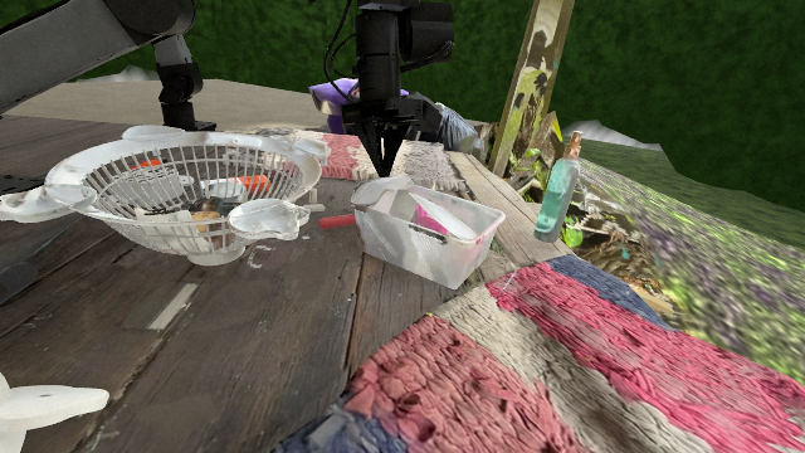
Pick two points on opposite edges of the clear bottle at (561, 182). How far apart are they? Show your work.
Actual span: about 13.9 cm
Endpoints: (542, 241), (574, 144)
Apparent span = sqrt((574 - 542)^2 + (241 - 144)^2) = 102 px
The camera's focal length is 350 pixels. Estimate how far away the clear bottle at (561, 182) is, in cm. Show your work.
Distance = focal length * actual span / apparent span = 350 * 13.9 / 102 = 47.7 cm
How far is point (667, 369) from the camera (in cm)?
30.1
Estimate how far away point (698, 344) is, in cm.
33.3
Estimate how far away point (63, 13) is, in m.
0.351
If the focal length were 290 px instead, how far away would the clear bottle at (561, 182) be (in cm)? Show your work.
Distance = focal length * actual span / apparent span = 290 * 13.9 / 102 = 39.5 cm
